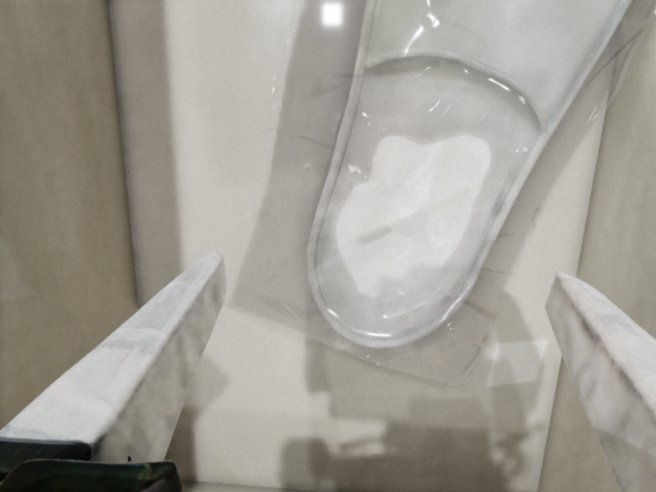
If you want to line up with the spot at <629, 150>, is it a left or a right move?
right
What is the lateral distance, with direction, from the gripper tips to the spot at <40, 144>? (in cm) No need to be exact. Positive means right.
-15
Would moving the gripper 6 cm in its pointing direction leave it still before the spot at <629, 150>? Return a boolean.
true
How far in the gripper's pointing direction does the spot at <40, 144> lie beyond the fingertips? (in cm) No need to be exact.
7
